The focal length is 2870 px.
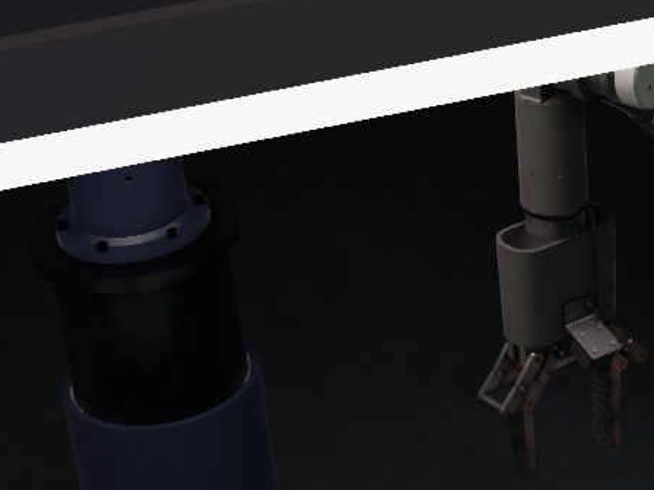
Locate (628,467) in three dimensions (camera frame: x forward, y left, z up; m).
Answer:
(3.754, -0.394, -0.291)

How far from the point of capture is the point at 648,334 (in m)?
4.04

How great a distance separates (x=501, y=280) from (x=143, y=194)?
483mm

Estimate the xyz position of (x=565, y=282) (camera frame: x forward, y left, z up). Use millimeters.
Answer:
(2041, -170, -26)

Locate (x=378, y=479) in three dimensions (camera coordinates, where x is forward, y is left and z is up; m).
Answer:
(3.800, -0.069, -0.310)

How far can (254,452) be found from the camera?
2563 mm

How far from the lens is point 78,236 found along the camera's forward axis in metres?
2.47

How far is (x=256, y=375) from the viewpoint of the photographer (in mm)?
2554

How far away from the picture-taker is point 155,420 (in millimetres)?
2504

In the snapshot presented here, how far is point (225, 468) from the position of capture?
8.326 feet

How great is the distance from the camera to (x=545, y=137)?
78.24 inches

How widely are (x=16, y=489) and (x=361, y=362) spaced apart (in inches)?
20.80

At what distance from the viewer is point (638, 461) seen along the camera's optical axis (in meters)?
3.76

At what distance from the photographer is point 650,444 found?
3795 mm

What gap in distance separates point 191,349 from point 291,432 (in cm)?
145.5
